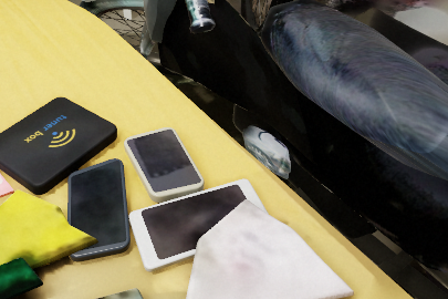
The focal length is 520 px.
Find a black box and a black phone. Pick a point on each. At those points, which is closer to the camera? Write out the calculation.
Black box: at (32, 140), depth ≈ 61.9 cm
Black phone: at (97, 198), depth ≈ 55.9 cm
Compare the depths: 55.9 < 61.9
Closer: black phone
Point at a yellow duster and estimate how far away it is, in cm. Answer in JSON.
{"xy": [51, 230], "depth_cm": 51.9}
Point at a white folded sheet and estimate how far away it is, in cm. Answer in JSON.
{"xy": [246, 239], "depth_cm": 50.6}
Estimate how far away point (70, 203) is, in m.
0.555
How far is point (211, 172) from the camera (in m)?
0.604
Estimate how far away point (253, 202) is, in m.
0.560
